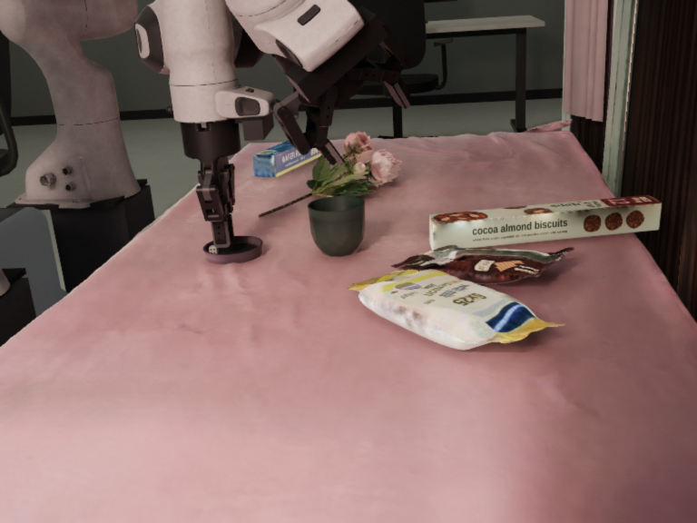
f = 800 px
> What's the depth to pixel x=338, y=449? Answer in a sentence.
From the viewpoint of this photo, pixel x=338, y=449 is 63.7 centimetres away.
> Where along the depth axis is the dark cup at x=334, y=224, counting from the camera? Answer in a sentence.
The estimated depth of the dark cup at x=334, y=224 from the camera is 104.1 centimetres.
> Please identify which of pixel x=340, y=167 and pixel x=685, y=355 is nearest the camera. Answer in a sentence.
Pixel x=340, y=167 and pixel x=685, y=355 differ in depth, and the closer of them is pixel x=685, y=355.
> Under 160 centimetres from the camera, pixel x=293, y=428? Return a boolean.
true
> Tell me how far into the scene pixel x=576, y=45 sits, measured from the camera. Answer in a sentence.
Pixel x=576, y=45 is at a depth of 220.4 centimetres.
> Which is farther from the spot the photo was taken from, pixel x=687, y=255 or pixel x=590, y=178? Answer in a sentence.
Of pixel x=687, y=255 and pixel x=590, y=178, the more distant from the viewpoint is pixel x=590, y=178.
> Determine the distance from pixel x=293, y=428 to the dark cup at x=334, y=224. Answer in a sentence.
Measured point to point, pixel x=293, y=428 and the dark cup at x=334, y=224 are 41.6 centimetres apart.
